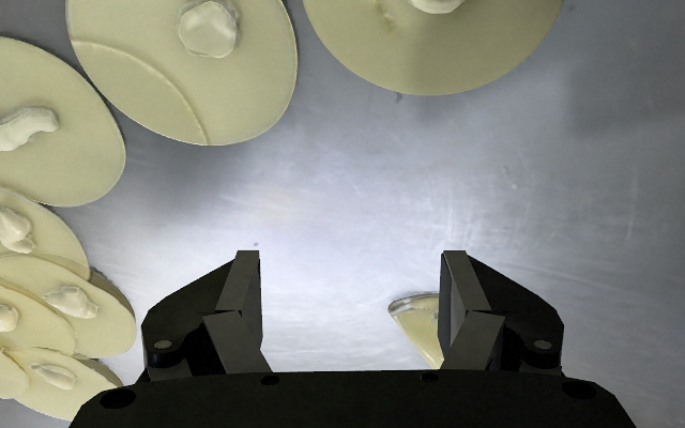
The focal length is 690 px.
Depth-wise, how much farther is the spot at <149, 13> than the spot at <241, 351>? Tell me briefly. 11.1 cm behind.
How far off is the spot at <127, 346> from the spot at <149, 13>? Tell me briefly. Roughly 21.6 cm.
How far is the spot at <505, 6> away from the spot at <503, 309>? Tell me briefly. It comes to 11.7 cm.
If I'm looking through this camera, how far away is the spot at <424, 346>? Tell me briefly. Around 34.9 cm.
